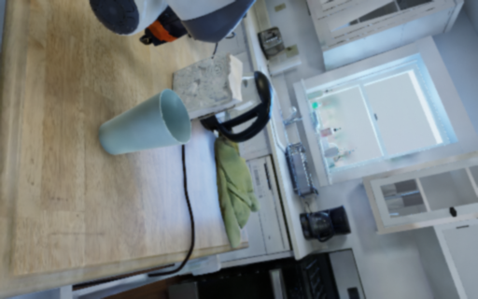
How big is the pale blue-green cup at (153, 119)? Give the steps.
Real size ≈ 14.3 cm
Edges: (99, 128), (188, 114)
Size in pixels = √((188 - 99)² + (128 - 114)²) = 90 px
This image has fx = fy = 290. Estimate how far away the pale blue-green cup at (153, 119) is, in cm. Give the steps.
Distance = focal length × real size / size in pixels = 290 × 14.3 / 90 = 46.1 cm
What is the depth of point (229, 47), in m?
2.309
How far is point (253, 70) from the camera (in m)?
2.170
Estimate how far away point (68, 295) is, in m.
0.423
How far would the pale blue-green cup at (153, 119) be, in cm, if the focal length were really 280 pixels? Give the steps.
Distance = focal length × real size / size in pixels = 280 × 14.3 / 90 = 44.5 cm
